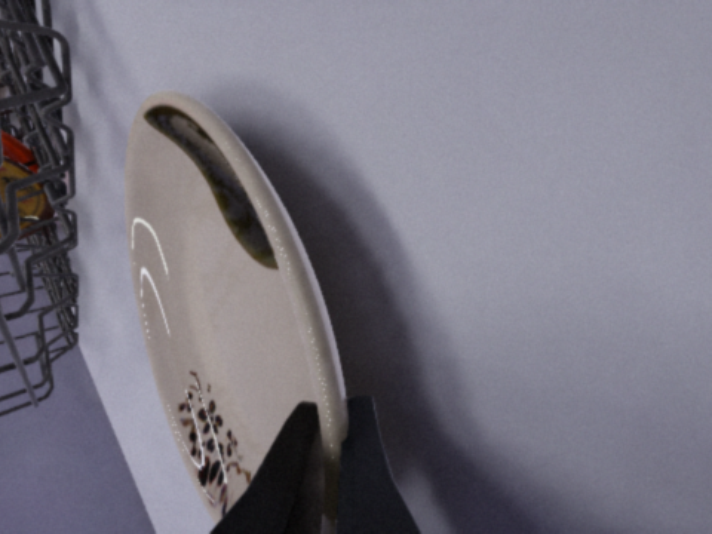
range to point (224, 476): 152 millimeters
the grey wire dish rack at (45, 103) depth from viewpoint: 225 millimeters
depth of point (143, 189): 149 millimeters
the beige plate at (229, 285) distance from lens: 131 millimeters
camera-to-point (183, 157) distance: 126 millimeters
